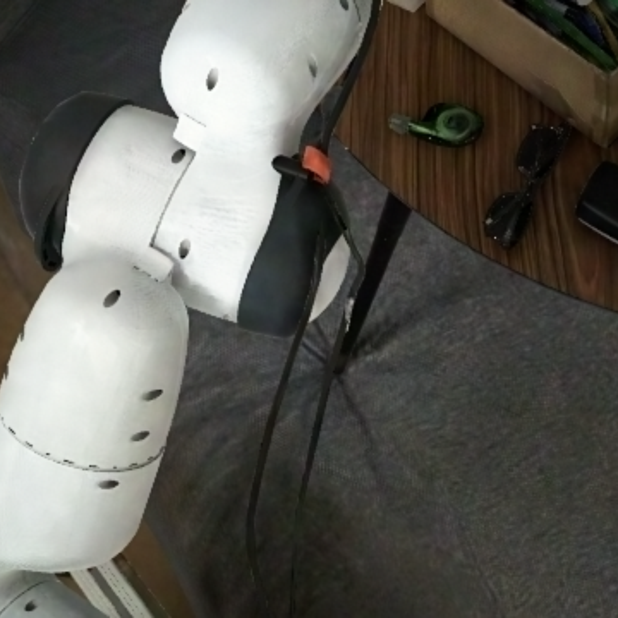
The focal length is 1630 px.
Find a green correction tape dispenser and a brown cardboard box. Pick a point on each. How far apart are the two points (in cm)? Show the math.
Green correction tape dispenser: at (448, 131), depth ≈ 149.0 cm
Brown cardboard box: at (524, 45), depth ≈ 145.5 cm
Difference in the image plane ≈ 9.8 cm
Depth difference = 149.0 − 145.5 = 3.5 cm
Straight-line distance = √(difference in the image plane² + depth difference²) = √(9.8² + 3.5²) = 10.4 cm
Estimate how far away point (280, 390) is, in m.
1.049
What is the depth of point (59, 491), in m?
0.998
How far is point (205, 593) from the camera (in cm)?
201.2
